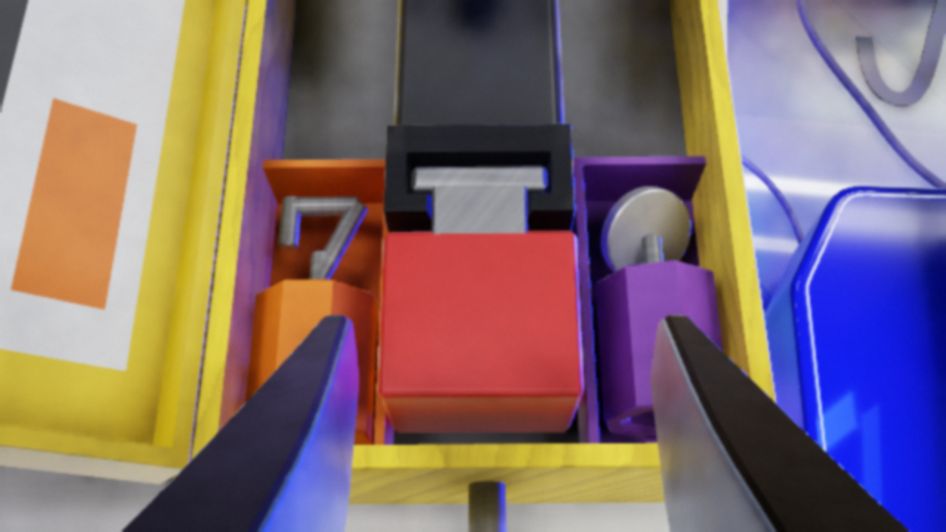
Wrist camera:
How far apart sideways are the gripper tips and the spot at x=651, y=251, and in what direction? Right 0.9 inches.
Report fingertip-to-red block at x=501, y=367 range. 0.6 inches.
How far away along the pointing direction is the spot at x=274, y=30 from the gripper fingertips? 2.8 inches.
The spot at x=265, y=368: how far in front of the fingers, along the direction the hand points? 0.8 inches.
Give the lateral move that would center the gripper on the spot at x=274, y=30. Left 1.4 inches.
Moving forward 3.4 inches along where it's aimed, does the hand stay short of the spot at x=651, y=251? (yes/no) No.
